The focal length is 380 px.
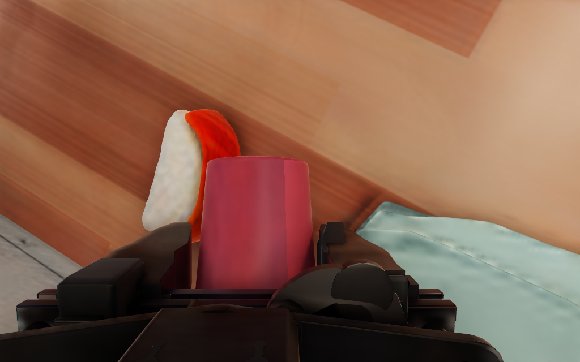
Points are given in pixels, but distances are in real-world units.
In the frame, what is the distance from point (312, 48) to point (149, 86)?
3.05 inches

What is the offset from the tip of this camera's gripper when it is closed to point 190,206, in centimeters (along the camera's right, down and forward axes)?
(-2.8, -2.0, 1.5)

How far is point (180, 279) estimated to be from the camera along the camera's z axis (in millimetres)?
108

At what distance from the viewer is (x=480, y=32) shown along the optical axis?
14.2 centimetres

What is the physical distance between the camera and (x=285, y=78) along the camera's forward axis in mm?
161

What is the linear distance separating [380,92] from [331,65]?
0.91 inches

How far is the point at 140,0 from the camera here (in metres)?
0.172

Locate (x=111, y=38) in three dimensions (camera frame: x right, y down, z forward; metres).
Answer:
(-0.083, -0.067, 0.177)

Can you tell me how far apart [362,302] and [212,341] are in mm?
33

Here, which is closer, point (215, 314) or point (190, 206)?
point (215, 314)

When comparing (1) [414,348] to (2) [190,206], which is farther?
(2) [190,206]

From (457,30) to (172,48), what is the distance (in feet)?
0.392

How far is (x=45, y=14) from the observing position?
18.4 centimetres

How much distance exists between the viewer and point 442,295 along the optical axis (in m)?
0.092

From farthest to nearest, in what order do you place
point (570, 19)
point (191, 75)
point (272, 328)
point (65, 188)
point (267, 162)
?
point (65, 188), point (191, 75), point (570, 19), point (267, 162), point (272, 328)

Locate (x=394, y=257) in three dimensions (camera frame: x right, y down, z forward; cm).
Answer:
(4.2, 3.1, 15.1)

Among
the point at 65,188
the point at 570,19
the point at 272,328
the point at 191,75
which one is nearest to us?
the point at 272,328

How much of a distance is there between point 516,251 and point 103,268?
0.140m

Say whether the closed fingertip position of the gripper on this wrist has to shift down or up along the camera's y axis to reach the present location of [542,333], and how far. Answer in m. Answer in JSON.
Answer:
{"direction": "down", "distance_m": 0.027}

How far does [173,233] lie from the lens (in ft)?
0.397

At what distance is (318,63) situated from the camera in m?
0.157

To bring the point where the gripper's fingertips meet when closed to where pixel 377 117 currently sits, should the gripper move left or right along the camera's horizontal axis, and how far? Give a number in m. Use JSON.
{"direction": "right", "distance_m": 0.046}

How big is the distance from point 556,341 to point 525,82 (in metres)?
0.097

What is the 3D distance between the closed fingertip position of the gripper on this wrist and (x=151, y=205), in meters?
0.053

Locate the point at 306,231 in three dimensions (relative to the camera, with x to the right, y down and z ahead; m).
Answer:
(0.005, 0.016, 0.118)

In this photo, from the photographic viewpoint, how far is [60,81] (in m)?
0.186

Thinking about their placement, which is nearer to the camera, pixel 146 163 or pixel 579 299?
pixel 579 299
